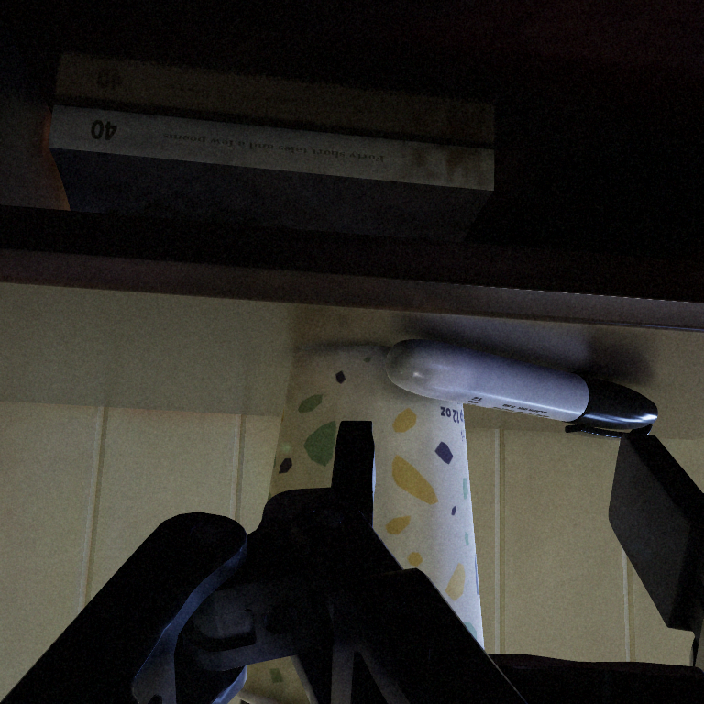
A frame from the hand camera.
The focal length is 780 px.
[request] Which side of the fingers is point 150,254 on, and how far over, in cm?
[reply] I'd say 8.3 centimetres to the left.
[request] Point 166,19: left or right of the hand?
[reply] Left, no doubt.
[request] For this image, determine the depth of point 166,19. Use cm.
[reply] Point 166,19 sits about 28.5 centimetres away.
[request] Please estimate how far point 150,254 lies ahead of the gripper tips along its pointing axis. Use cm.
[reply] 4.2 centimetres forward.
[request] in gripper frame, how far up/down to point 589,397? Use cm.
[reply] Go 2.7 centimetres down.
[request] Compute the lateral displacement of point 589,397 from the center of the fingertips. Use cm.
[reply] I'd say 5.2 centimetres to the right.
